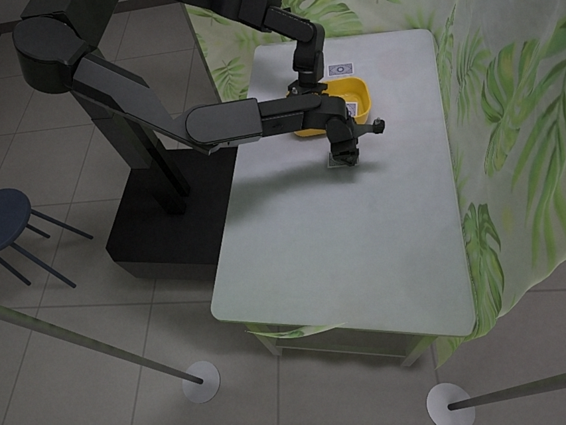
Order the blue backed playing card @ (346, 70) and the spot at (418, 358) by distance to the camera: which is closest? The blue backed playing card @ (346, 70) is the nearer one.
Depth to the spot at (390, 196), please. Somewhere near 1.03 meters.
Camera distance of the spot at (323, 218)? It's roughly 1.03 meters from the lens.
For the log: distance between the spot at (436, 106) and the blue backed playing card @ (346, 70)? It's about 0.31 meters.
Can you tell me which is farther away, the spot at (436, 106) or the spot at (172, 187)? The spot at (172, 187) is the more distant one.
